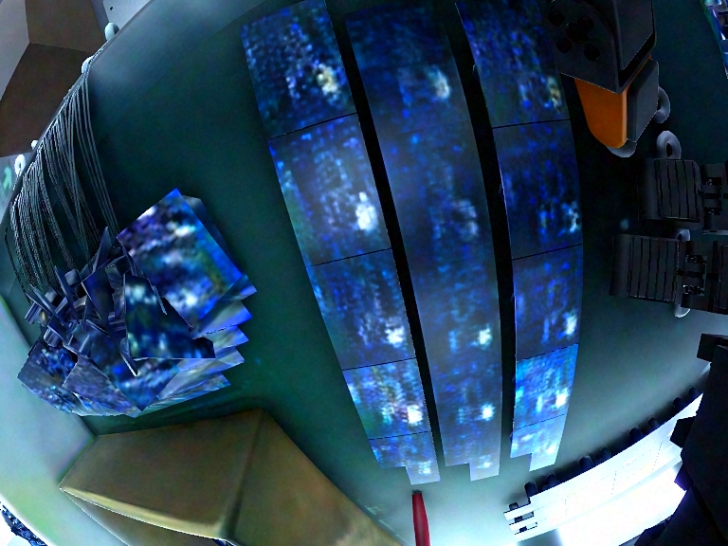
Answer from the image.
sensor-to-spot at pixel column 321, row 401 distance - 14 cm
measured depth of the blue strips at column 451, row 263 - 9 cm
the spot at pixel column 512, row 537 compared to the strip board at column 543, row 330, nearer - the strip board at column 543, row 330
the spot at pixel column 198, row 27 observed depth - 8 cm
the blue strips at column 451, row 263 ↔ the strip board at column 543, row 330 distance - 4 cm
